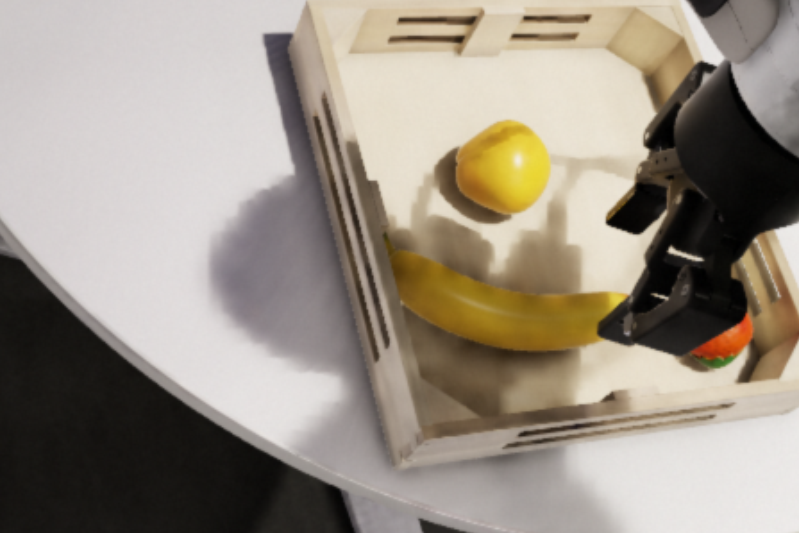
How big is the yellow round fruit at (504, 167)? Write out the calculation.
Real size: about 5.7 cm
Opposite edges: (473, 200), (537, 135)
Size in pixels = sqrt((537 - 473)^2 + (200 - 135)^2) = 91 px
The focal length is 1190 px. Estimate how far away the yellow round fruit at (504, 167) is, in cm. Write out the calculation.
Distance from the camera = focal length * real size / size in pixels = 1190 * 5.7 / 91 = 74.5 cm
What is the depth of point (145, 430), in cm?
145.5
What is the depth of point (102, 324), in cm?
68.5
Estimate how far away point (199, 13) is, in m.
0.802
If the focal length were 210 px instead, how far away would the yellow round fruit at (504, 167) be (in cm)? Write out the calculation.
Distance from the camera = focal length * real size / size in pixels = 210 * 5.7 / 91 = 13.2 cm
